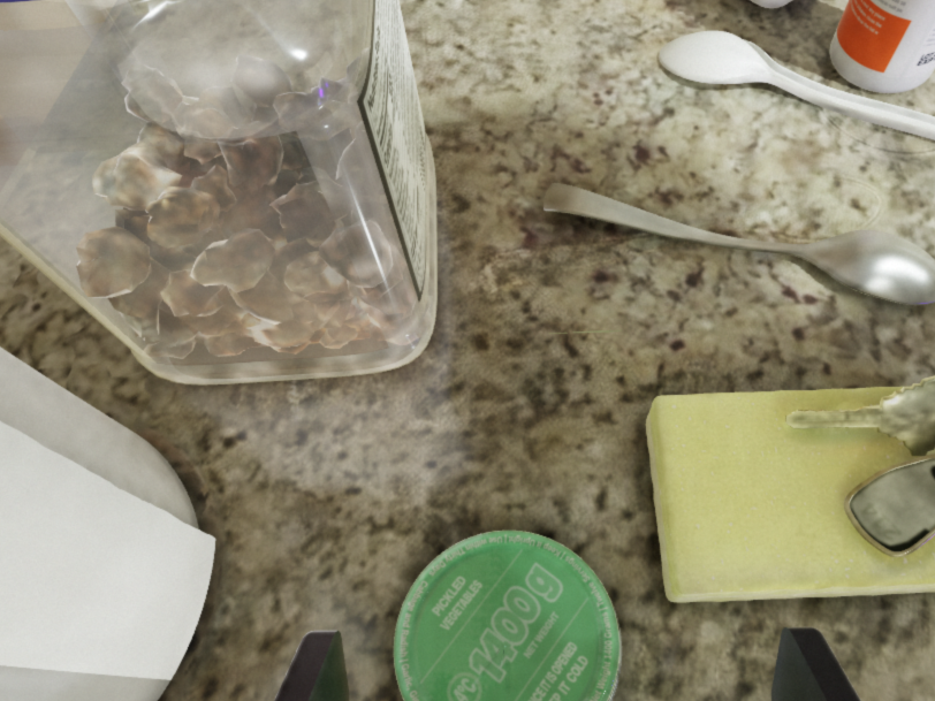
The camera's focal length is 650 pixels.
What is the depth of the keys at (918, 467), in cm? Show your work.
Actual size ~ 5.7 cm
Edges: (904, 555), (934, 376)
Apparent size = sqrt((934 - 904)**2 + (555 - 376)**2) = 181 px
Depth = focal length * actual size / apparent size = 650 * 5.7 / 181 = 20.5 cm
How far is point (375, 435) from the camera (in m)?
0.248
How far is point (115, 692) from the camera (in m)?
0.191
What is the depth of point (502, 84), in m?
0.322
